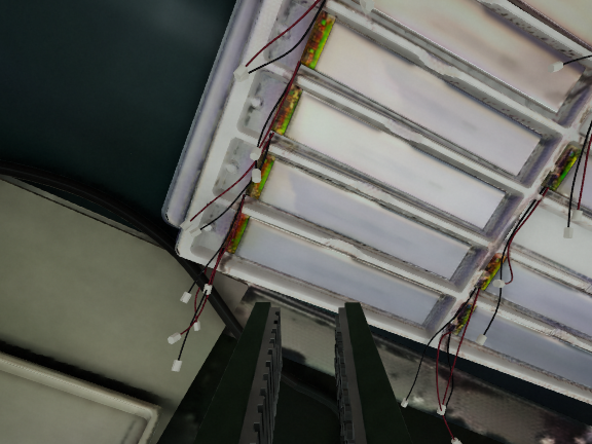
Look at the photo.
| depth to the point at (272, 228) | 0.179 m |
| range the point at (169, 323) to the point at (118, 355) | 0.041 m |
| sensor-to-point at (28, 324) distance | 0.215 m |
| the point at (270, 379) vs the point at (399, 148) farther | the point at (399, 148) |
| depth of the point at (118, 355) | 0.222 m |
| the point at (384, 302) depth | 0.193 m |
